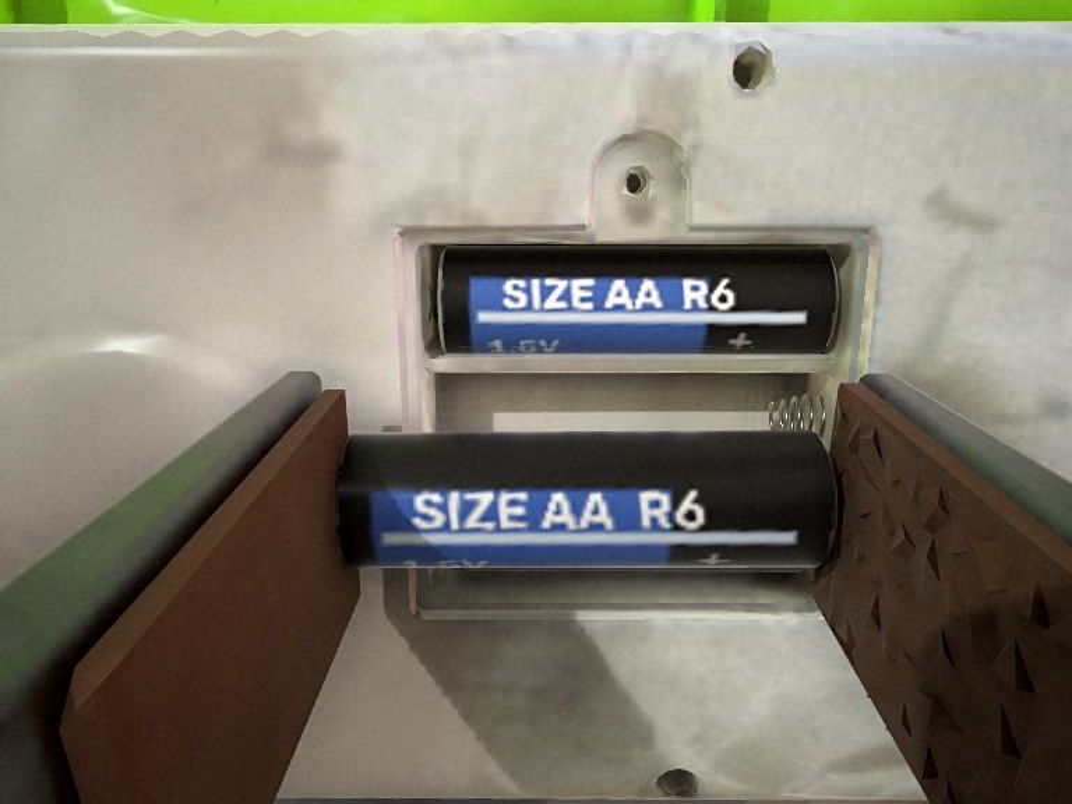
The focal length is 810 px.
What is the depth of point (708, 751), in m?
0.109
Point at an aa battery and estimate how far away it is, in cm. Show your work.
Position in the image: (515, 514)
Endpoints: (333, 499), (837, 499)
Apparent size = 837 - 333 = 504 px
True size: about 4.8 cm
Distance from the camera = focal length * true size / apparent size = 810 * 4.8 / 504 = 7.7 cm
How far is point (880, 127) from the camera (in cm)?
8.9
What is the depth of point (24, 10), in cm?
11.8
